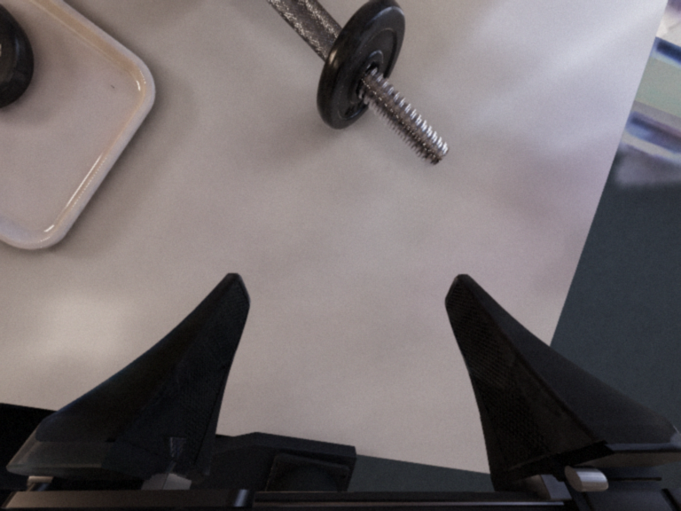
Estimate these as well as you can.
From the camera, how far is the silver dumbbell bar seen at <387, 96>?
=> about 0.194 metres
which one is more distant the black plate seen at <347, 64> or the point at <34, 176>
=> the point at <34, 176>
From this vantage point, how far off is the point at <273, 213>?
=> about 0.248 metres
